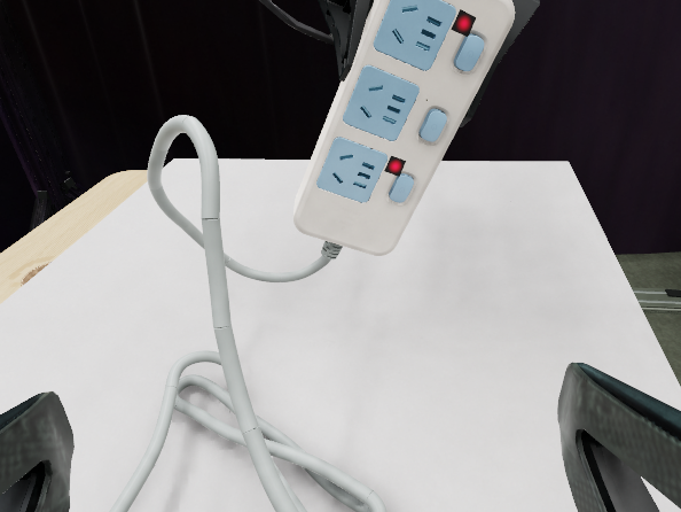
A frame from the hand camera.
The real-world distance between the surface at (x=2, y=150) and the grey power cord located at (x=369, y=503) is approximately 1720 mm.
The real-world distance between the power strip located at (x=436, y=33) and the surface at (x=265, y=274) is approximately 189 mm.
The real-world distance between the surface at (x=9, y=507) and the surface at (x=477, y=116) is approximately 1344 mm.
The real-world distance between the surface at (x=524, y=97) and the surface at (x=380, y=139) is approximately 1103 mm.
